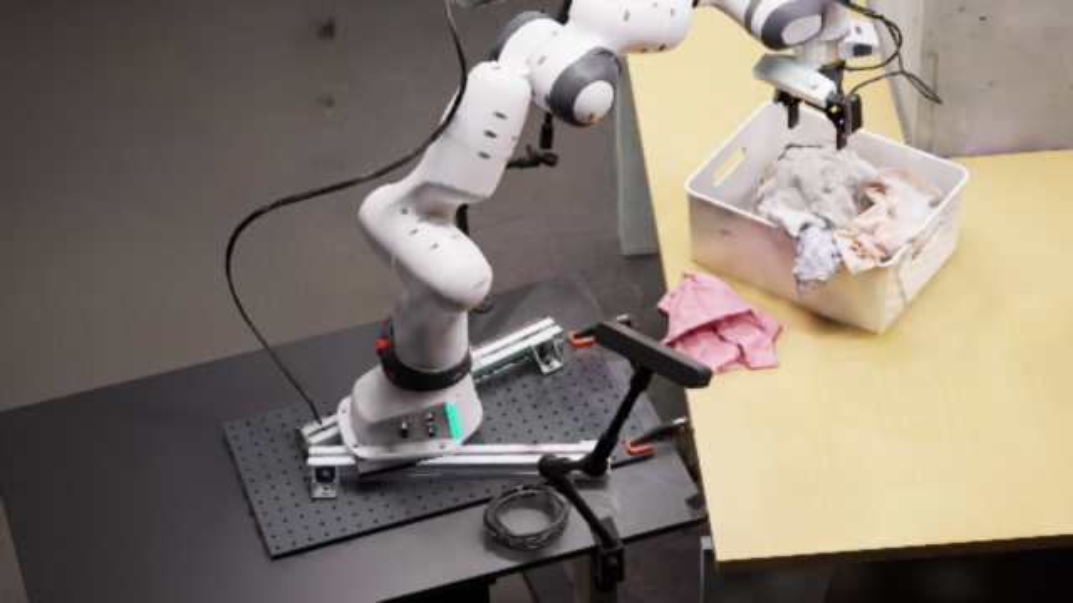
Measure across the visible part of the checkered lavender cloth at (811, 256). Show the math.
Real size ≈ 9.0 cm
Edge pixels: (800, 232), (824, 284)
Size in the image = √((824 - 800)² + (284 - 232)²) = 57 px
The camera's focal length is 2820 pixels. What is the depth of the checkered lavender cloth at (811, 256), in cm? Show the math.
Depth = focal length × real size / size in the image = 2820 × 9.0 / 57 = 445.3 cm
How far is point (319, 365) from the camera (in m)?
4.52
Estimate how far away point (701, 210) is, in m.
4.58
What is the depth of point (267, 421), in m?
4.41
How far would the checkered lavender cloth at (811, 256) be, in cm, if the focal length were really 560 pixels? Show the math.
Depth = focal length × real size / size in the image = 560 × 9.0 / 57 = 88.4 cm
